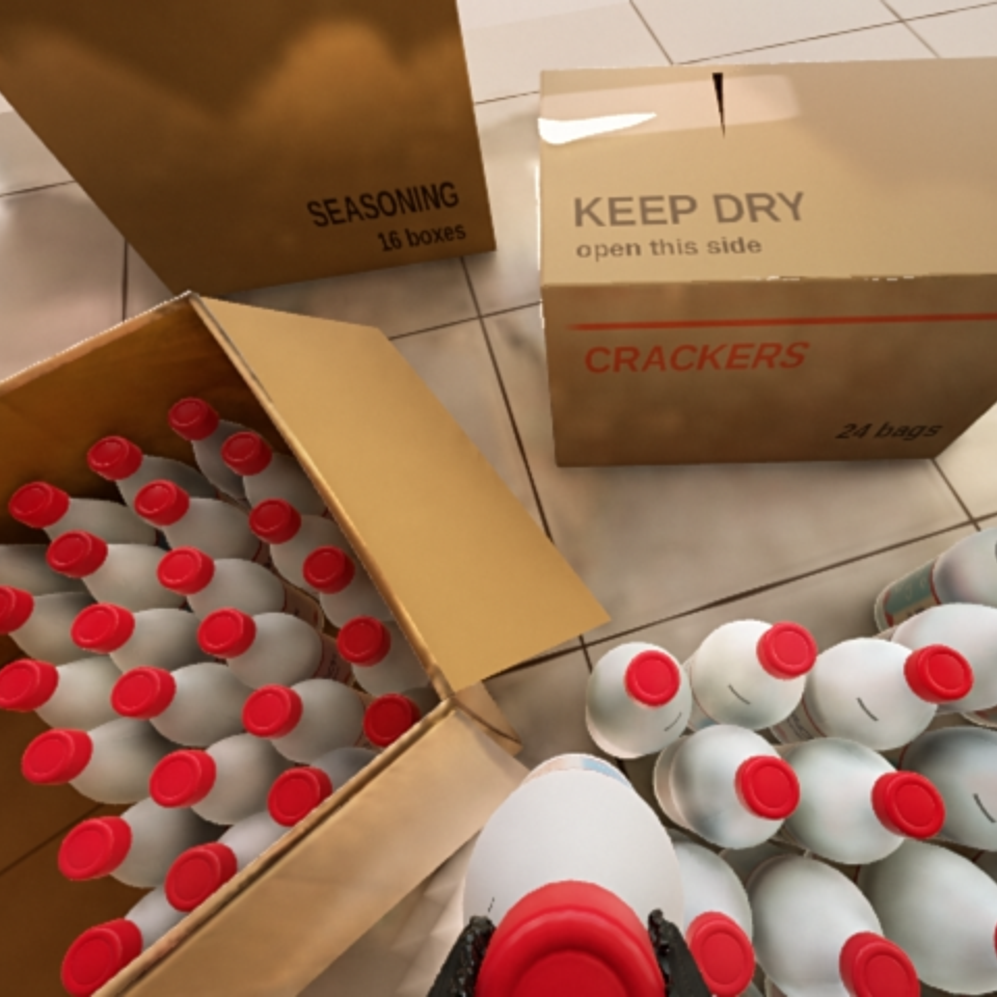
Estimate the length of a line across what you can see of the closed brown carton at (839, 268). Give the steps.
Physical size ≈ 34.1 cm
Edge pixels: (833, 60), (845, 460)
Size in pixels = √((845 - 833)² + (460 - 60)²) = 400 px
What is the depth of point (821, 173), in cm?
42.2
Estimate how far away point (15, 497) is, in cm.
39.4
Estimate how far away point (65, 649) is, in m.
0.40
